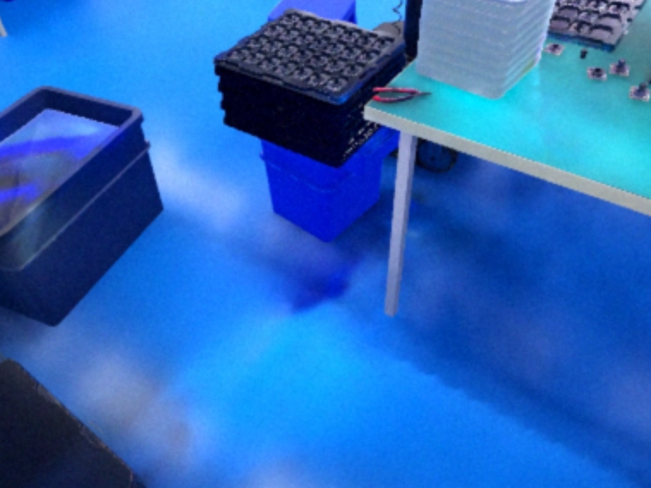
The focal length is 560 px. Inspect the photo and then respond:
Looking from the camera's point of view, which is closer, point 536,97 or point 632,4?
point 536,97

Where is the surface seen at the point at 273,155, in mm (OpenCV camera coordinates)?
(-172, -294, 1867)

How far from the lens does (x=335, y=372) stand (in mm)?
1630

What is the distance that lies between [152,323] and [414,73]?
43.04 inches

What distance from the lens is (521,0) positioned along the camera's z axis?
1.068 metres

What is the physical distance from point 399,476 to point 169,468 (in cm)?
59.0

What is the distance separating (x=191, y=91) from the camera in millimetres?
2710

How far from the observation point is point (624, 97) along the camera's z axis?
1.214 metres

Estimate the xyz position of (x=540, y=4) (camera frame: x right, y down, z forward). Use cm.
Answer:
(43.5, -48.6, 115.0)

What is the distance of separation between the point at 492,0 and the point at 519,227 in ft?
3.544

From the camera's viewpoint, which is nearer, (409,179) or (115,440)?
(409,179)

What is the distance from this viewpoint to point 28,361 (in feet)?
5.495

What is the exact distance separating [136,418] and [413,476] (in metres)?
0.759

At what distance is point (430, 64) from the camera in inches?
49.73

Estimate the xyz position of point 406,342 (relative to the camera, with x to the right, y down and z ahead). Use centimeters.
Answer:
(24.2, 29.7, 169.4)

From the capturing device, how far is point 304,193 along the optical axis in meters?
1.881

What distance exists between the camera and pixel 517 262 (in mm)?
1907

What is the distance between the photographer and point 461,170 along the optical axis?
224.6cm

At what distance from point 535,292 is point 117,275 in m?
1.384

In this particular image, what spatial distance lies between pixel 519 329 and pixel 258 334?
79.6 cm

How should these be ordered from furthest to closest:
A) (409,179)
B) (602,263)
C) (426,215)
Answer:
(426,215) → (602,263) → (409,179)

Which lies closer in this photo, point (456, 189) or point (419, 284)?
point (419, 284)

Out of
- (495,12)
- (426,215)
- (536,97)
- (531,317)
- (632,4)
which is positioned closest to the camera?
(495,12)
